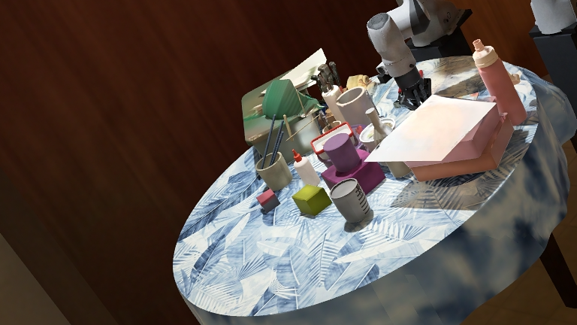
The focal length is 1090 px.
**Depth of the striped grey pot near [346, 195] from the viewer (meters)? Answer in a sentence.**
In this image, the depth of the striped grey pot near [346, 195] is roughly 2.99 metres.

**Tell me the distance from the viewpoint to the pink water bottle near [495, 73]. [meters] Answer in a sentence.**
In this image, the depth of the pink water bottle near [495, 73] is roughly 2.97 metres.

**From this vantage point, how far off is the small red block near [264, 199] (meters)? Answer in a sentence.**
The camera depth at the small red block near [264, 199] is 3.35 metres.

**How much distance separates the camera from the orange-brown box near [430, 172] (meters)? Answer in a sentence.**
The distance from the camera to the orange-brown box near [430, 172] is 3.02 metres.

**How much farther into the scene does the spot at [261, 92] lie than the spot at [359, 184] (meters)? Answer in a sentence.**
Depth-wise, the spot at [261, 92] exceeds the spot at [359, 184] by 0.66 metres.

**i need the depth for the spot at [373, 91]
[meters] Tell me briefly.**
The depth of the spot at [373, 91] is 3.66 metres.

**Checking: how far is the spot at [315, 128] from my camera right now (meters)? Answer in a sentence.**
The spot at [315, 128] appears at a camera distance of 3.53 metres.

